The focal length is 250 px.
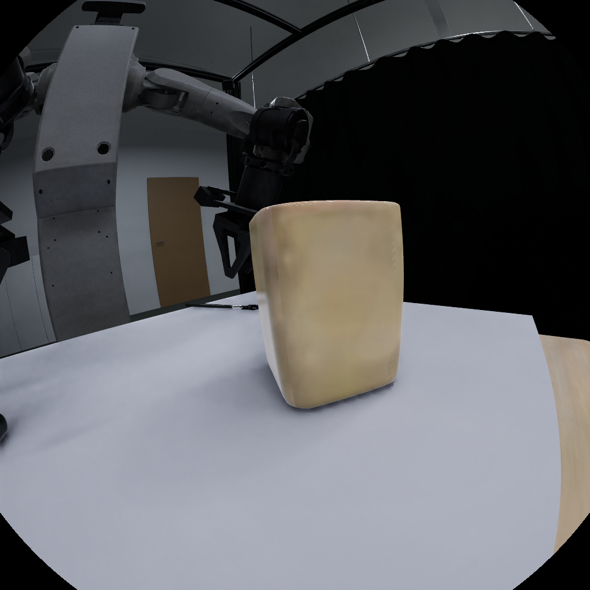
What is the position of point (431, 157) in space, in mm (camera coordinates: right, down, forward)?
(688, -694, 1009)

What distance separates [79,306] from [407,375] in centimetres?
56.3

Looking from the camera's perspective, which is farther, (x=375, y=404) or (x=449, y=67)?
(x=449, y=67)

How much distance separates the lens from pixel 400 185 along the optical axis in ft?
3.87

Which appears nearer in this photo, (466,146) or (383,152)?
(466,146)

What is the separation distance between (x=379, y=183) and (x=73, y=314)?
4.742 ft

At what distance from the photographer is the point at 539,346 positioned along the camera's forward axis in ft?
0.46

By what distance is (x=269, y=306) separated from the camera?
0.402ft

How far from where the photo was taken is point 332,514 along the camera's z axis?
6.6 centimetres

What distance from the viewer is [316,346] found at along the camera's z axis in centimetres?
12.0

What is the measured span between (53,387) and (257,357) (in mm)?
203

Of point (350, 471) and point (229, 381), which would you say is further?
point (229, 381)

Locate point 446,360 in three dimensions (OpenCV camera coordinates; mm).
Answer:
(114, 49, 162)

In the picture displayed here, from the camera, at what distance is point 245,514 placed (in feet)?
0.22

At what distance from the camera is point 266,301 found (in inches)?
5.05

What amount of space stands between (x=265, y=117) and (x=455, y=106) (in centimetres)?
122.8

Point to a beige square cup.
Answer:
(316, 284)

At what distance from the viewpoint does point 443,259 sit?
110.2 cm
